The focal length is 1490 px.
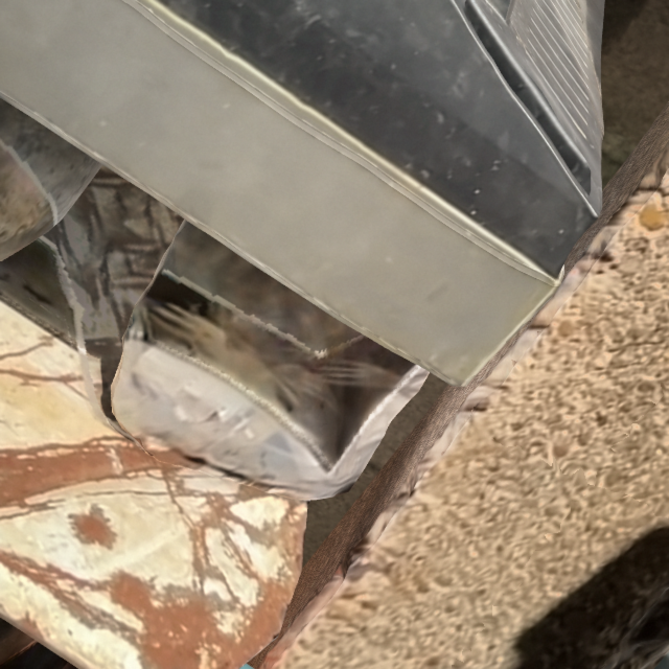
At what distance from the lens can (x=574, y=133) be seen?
729mm

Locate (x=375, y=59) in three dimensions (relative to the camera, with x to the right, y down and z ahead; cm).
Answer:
(1.9, -12.3, 66.8)

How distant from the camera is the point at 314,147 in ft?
2.245

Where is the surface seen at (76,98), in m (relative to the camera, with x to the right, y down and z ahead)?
(-0.121, -0.110, 0.698)

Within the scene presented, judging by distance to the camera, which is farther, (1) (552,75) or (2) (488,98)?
(1) (552,75)

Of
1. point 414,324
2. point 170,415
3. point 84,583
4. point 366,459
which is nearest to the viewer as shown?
point 414,324

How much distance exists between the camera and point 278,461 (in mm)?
879

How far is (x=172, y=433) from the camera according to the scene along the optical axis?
87.2 cm

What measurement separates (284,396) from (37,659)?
316 mm

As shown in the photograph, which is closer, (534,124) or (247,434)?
(534,124)

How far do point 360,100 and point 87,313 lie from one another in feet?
1.042

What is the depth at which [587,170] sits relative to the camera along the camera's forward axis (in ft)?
2.350

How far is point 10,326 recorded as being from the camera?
2.933 ft

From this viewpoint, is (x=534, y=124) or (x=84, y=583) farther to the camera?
(x=84, y=583)

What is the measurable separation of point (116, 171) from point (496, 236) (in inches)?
7.20

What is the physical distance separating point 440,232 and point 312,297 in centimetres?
7.4

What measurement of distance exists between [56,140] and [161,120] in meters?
0.131

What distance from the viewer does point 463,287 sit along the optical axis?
70.8cm

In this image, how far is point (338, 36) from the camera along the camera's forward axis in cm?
66.6

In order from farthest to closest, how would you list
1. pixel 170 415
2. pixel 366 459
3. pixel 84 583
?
pixel 366 459
pixel 170 415
pixel 84 583

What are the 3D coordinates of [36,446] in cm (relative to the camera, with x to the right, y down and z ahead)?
(-17.0, 6.4, 84.6)

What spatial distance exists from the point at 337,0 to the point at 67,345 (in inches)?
13.19

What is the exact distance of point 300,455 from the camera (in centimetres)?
87.8
